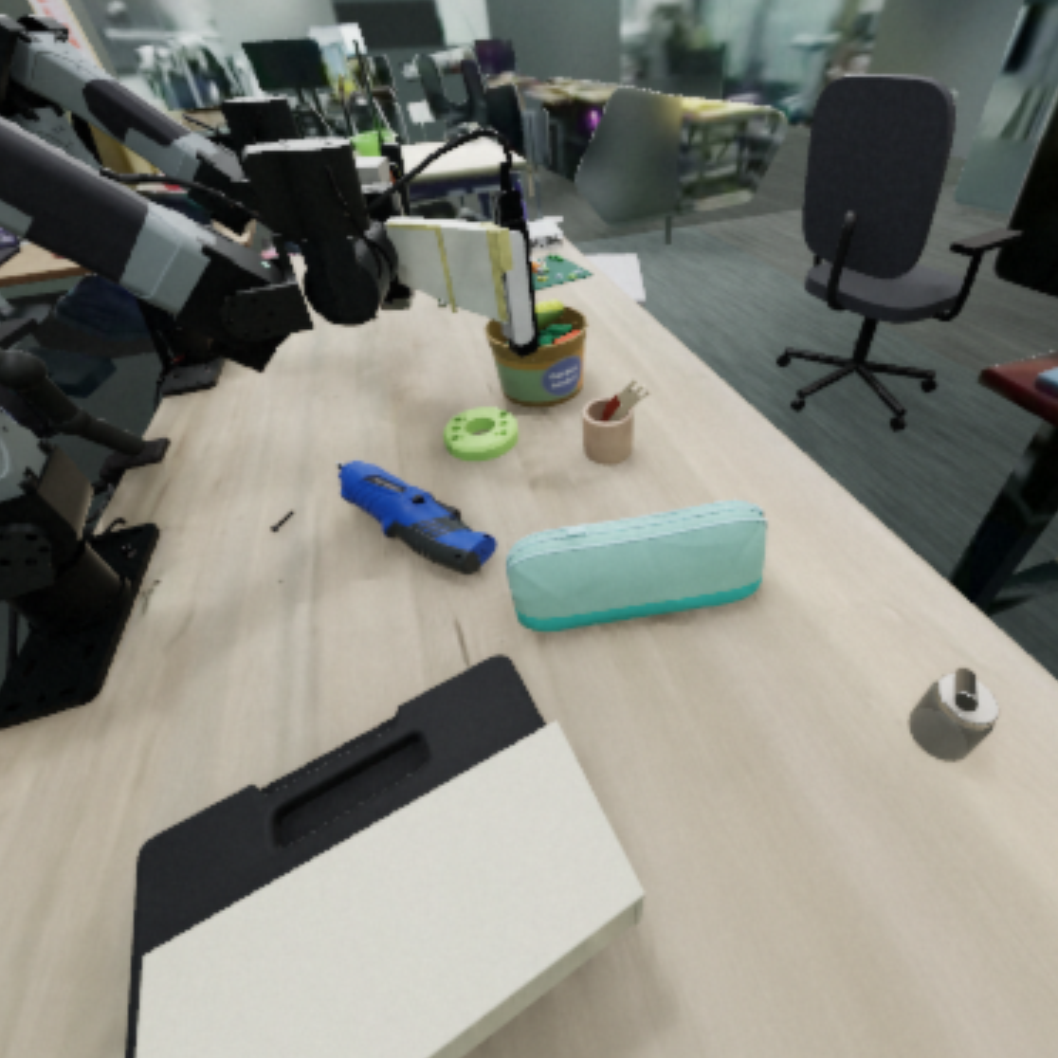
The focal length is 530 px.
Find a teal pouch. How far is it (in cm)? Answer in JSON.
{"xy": [567, 558], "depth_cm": 41.1}
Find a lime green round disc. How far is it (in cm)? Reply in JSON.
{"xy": [462, 430], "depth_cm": 64.1}
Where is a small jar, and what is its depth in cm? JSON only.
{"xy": [937, 723], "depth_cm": 34.2}
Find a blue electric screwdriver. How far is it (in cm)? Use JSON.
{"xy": [393, 513], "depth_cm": 50.9}
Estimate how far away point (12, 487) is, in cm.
37.2
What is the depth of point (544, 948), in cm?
21.5
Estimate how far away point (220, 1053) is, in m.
0.20
